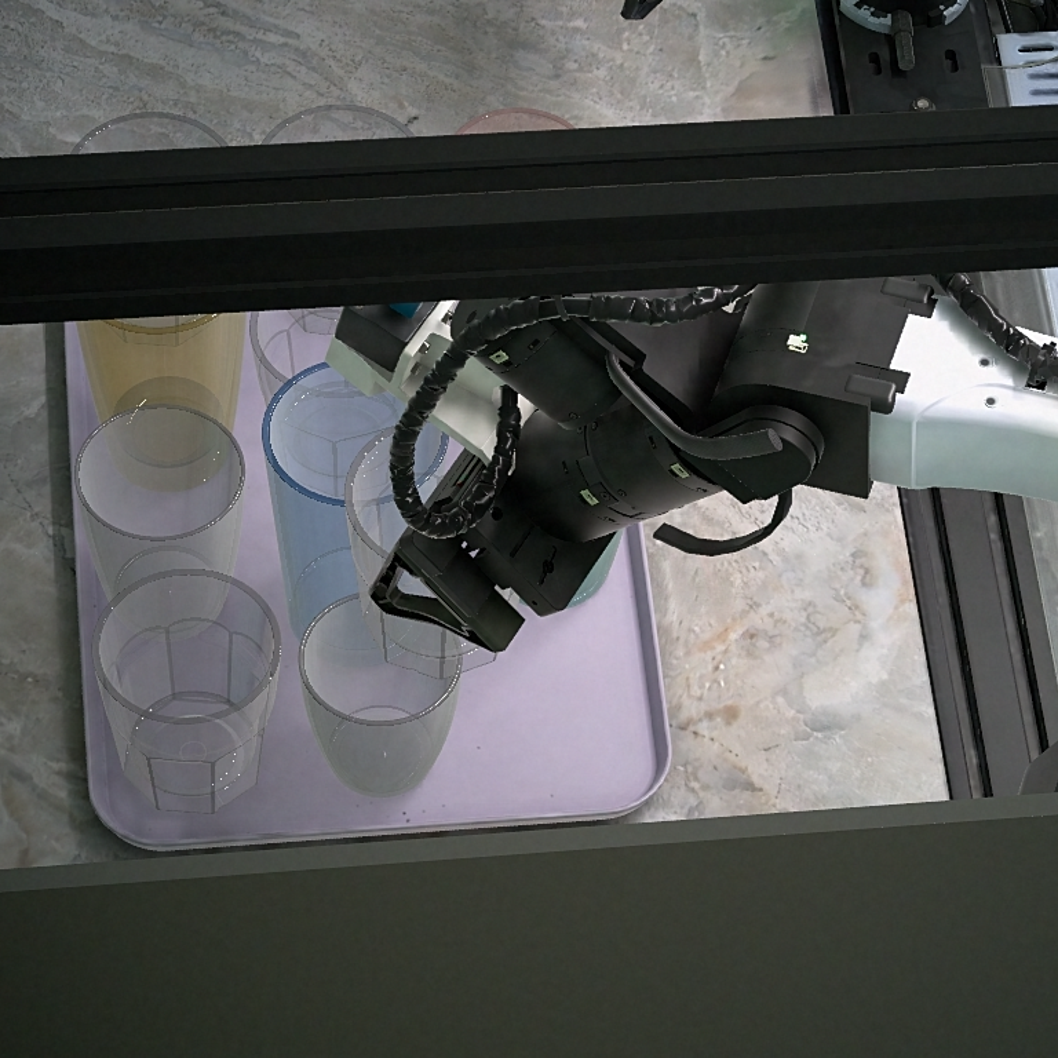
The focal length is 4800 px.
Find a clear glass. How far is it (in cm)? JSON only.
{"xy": [166, 459], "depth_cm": 221.9}
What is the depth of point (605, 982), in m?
1.14
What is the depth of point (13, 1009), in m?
1.11
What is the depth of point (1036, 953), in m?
1.15
